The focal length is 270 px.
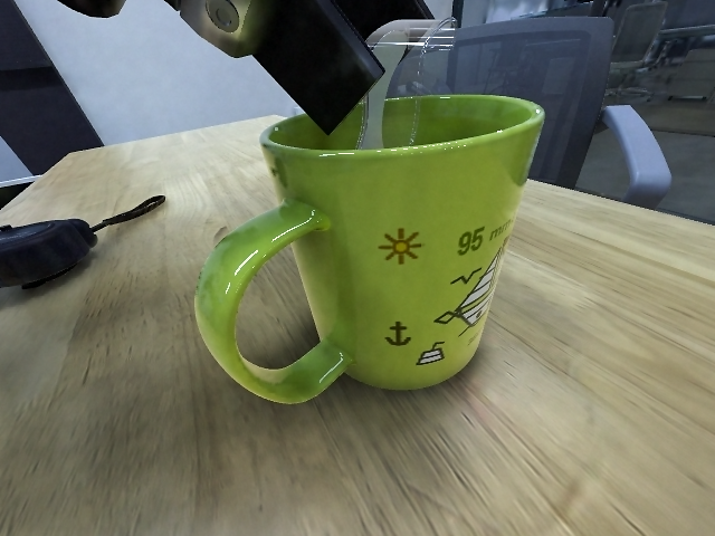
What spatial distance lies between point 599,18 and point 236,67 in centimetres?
158.5

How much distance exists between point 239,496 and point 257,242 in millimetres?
88

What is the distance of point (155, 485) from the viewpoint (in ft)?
0.311

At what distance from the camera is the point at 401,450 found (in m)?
0.096

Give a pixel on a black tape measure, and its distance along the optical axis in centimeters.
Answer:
(51,239), 19.2 centimeters

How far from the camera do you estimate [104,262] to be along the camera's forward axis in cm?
22.0

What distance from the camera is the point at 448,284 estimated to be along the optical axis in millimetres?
78

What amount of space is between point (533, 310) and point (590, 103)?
63.3 centimetres

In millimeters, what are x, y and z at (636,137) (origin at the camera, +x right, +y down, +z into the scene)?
(443, -207, 431)

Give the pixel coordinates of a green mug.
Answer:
(381, 213)

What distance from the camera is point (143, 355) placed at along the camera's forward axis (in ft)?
0.462

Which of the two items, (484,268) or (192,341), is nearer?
(484,268)

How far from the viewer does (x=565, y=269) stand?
0.161 m

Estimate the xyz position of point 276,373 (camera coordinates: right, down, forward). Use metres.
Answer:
(-0.028, 0.036, 0.094)

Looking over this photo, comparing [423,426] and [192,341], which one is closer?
[423,426]

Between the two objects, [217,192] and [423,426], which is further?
[217,192]

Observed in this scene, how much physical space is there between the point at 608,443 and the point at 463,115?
0.422 feet

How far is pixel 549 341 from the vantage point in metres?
0.124

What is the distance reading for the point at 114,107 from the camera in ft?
4.288
